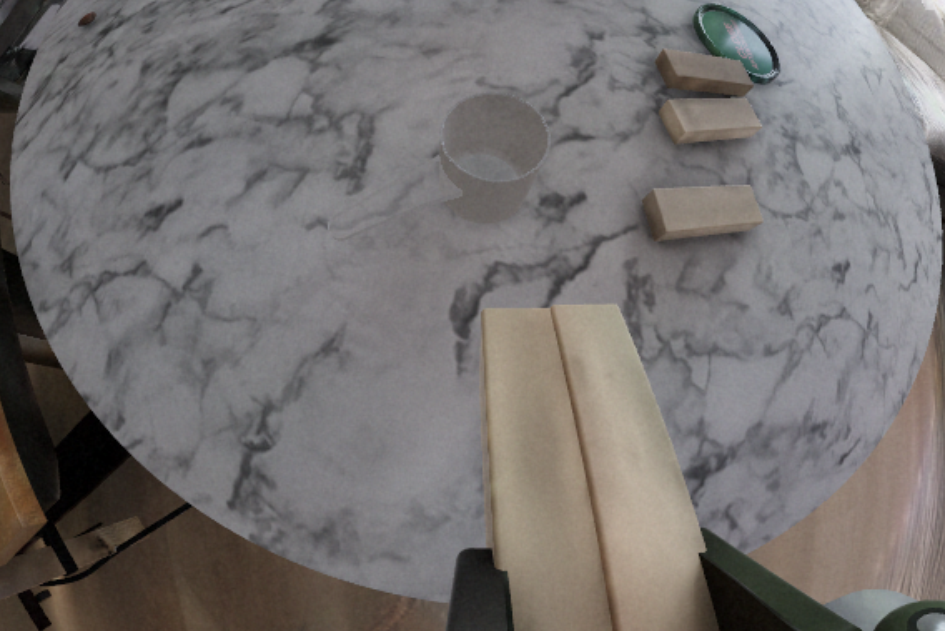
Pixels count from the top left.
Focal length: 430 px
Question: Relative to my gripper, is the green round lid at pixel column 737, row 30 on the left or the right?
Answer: Right for the green round lid at pixel column 737, row 30.

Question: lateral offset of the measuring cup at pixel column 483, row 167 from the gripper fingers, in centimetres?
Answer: It comes to 1.6 cm left.

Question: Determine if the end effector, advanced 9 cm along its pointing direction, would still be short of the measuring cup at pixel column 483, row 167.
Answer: yes

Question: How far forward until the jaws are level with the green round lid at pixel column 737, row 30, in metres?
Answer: Roughly 0.180 m.

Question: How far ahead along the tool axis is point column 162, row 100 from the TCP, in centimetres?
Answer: 12.5 cm ahead.

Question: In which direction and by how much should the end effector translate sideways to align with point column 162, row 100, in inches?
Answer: Should be 8.8 in left.

